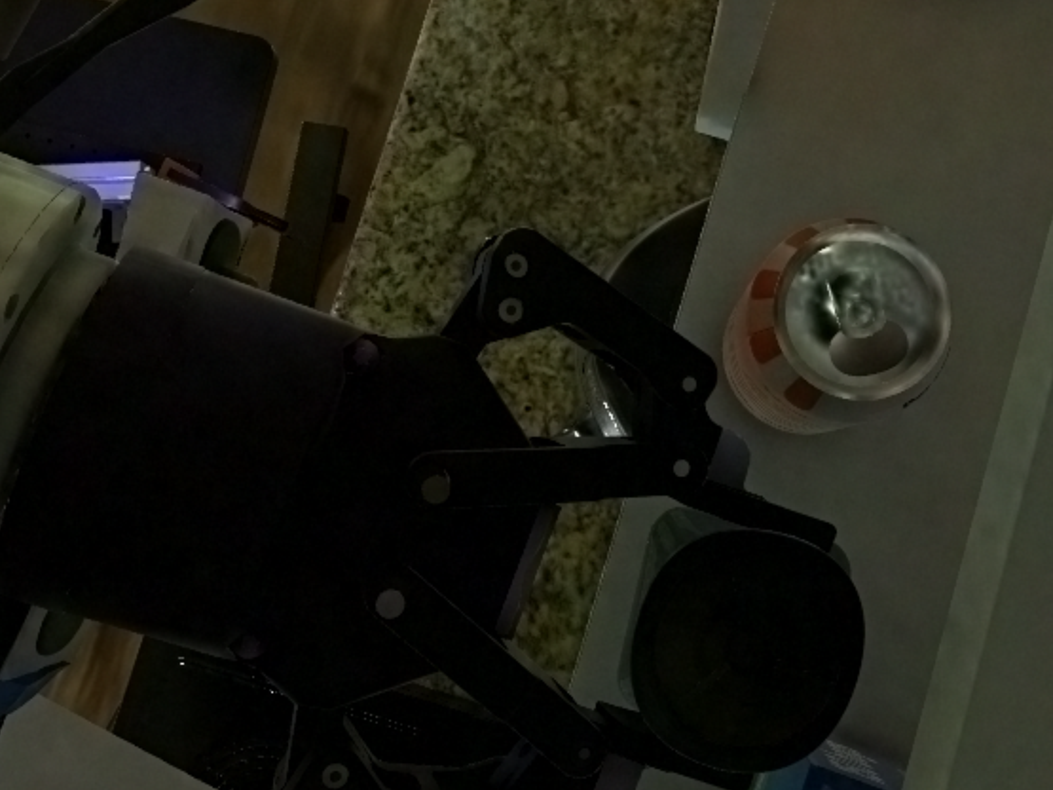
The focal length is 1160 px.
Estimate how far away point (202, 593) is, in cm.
21.6
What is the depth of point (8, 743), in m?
0.468
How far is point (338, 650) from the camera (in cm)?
24.2
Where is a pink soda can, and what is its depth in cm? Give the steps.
Position in the image: (830, 344)
Opposite edges: (810, 224), (860, 423)
Size in pixels = √((860 − 810)² + (423 − 224)²) = 205 px
Physical size ≈ 6.5 cm
Depth = focal length × physical size / size in pixels = 1160 × 6.5 / 205 = 36.8 cm
